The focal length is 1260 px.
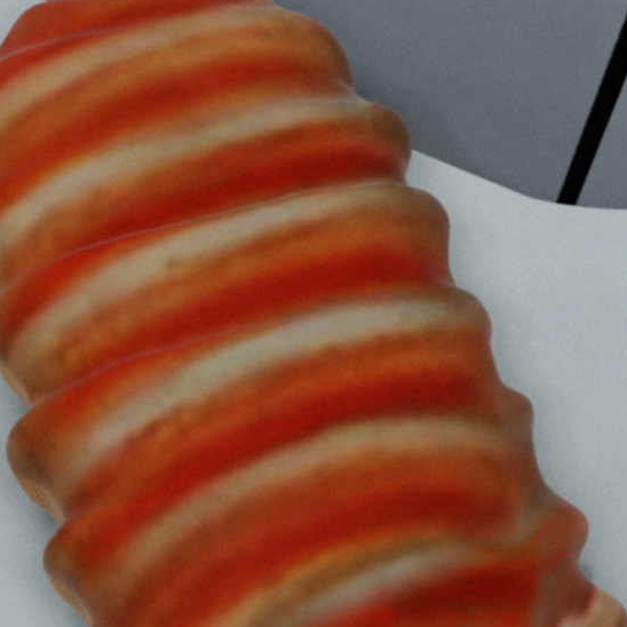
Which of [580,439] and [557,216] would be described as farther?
[557,216]

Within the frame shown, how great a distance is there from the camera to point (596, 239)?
0.706 ft

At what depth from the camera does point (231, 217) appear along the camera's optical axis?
0.165 metres

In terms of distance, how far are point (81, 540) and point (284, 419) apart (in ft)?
0.091

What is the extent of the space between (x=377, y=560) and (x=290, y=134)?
0.064 meters

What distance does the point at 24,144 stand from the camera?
177 mm

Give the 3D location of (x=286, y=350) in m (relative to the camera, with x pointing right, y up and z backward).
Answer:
(-0.003, -0.005, -0.156)

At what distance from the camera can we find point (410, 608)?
0.467 feet

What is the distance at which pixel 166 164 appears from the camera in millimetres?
173

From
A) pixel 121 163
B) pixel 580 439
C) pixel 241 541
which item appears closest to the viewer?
pixel 241 541

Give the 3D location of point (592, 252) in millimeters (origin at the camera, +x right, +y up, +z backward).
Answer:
(48, 11, -214)

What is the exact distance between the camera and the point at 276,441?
0.497ft

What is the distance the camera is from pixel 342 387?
156 millimetres

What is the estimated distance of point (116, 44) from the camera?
0.184 m

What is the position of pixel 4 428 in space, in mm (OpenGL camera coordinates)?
(-45, -17, -188)

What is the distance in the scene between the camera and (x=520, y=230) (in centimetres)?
21.5

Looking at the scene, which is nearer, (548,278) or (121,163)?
(121,163)

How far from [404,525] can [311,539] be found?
0.036ft

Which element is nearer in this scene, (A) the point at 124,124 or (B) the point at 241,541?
(B) the point at 241,541

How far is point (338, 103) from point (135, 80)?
2.9 cm

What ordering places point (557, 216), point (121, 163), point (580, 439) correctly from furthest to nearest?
point (557, 216)
point (580, 439)
point (121, 163)

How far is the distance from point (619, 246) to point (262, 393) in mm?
87

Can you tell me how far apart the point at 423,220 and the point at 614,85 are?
8.2cm
